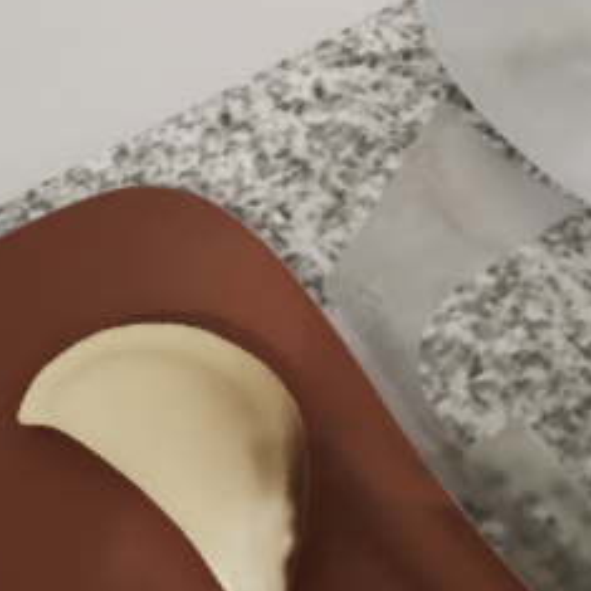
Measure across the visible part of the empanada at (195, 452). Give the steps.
Physical span ≈ 4.5 cm
Endpoints: (155, 500), (269, 369)
Apparent span = √((269 − 155)² + (500 − 369)²) = 174 px
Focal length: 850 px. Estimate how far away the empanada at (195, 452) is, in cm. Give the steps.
Depth = focal length × physical span ÷ apparent span = 850 × 4.5 ÷ 174 = 22.0 cm
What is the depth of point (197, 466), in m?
0.21
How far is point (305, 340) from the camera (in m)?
0.26
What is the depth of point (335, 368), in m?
0.25
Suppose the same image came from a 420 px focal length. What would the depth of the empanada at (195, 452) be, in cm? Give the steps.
Depth = focal length × physical span ÷ apparent span = 420 × 4.5 ÷ 174 = 10.9 cm
